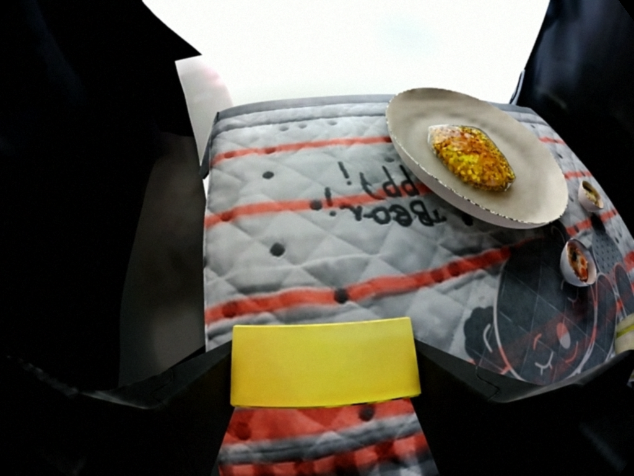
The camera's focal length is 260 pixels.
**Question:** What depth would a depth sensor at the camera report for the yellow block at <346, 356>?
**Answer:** 7.6 centimetres

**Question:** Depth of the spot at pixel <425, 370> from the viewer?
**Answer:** 6.9 centimetres

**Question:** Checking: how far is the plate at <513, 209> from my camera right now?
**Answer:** 18.5 centimetres

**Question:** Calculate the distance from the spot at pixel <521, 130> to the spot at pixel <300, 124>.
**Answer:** 26.0 centimetres

